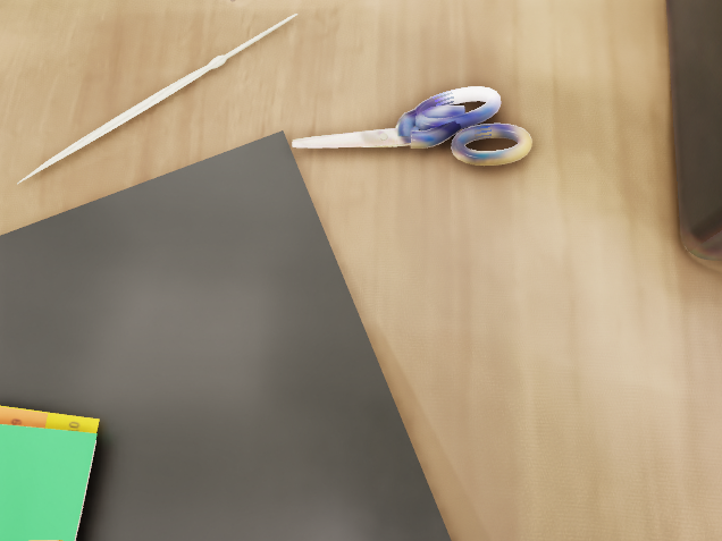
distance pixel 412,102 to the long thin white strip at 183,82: 138 mm.
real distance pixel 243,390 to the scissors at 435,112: 188 mm.
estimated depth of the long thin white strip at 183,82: 396 mm.
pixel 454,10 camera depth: 409 mm.
